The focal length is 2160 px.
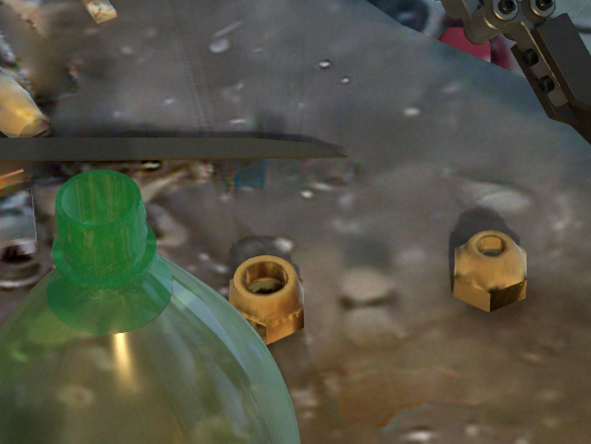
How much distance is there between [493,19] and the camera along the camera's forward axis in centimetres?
67.5

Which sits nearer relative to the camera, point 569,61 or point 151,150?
point 569,61

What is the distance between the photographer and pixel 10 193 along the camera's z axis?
0.771 m

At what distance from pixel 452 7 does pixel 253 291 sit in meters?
0.120

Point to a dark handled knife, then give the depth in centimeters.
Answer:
[210, 147], 78.4 centimeters

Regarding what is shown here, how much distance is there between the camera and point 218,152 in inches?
30.76

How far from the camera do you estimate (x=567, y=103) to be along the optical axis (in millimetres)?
693

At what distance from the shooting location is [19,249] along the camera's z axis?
75.6 centimetres

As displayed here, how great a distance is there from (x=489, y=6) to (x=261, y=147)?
0.446 feet

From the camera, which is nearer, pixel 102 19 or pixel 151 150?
pixel 151 150

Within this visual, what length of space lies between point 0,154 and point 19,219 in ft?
0.122

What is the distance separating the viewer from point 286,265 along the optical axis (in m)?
0.722

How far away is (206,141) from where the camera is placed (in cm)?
78.6

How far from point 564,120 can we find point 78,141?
0.193 m

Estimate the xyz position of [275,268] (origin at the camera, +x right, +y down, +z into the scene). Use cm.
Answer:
(-0.7, 1.5, 72.4)

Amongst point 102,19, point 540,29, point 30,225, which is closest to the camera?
point 540,29

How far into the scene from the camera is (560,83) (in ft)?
2.232

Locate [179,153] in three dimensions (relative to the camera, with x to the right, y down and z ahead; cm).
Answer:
(-4.2, -2.5, 78.2)
